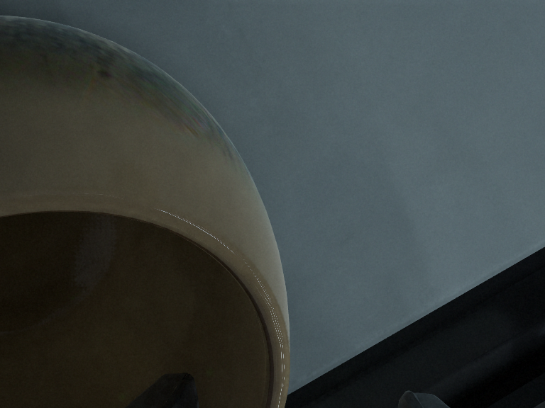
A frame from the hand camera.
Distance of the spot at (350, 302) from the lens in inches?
Around 10.2 inches.
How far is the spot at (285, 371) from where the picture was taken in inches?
Around 5.4 inches.
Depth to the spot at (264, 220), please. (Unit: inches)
The camera is 5.6 inches from the spot at (264, 220).
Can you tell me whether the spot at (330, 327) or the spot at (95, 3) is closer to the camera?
The spot at (95, 3) sits closer.
